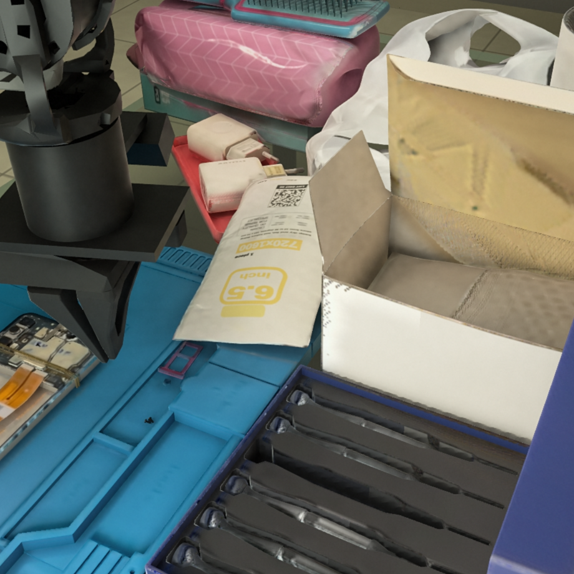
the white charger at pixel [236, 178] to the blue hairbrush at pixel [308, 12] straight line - 16 centimeters
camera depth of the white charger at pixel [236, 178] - 68 centimeters
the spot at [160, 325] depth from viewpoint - 59 centimeters
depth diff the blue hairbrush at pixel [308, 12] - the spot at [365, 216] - 20 centimeters
